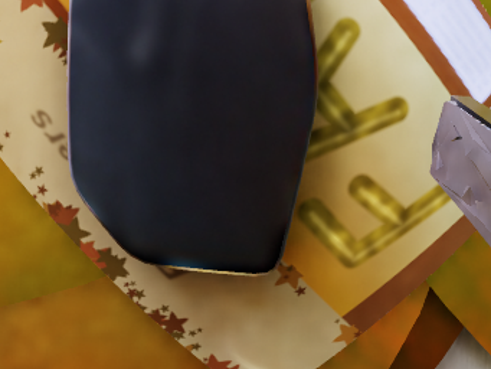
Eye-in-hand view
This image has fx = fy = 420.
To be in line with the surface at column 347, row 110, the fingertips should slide 4 centimetres right.
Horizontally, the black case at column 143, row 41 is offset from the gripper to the left.
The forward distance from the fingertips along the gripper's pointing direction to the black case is 4 centimetres.
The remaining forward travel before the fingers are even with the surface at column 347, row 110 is 5 centimetres.
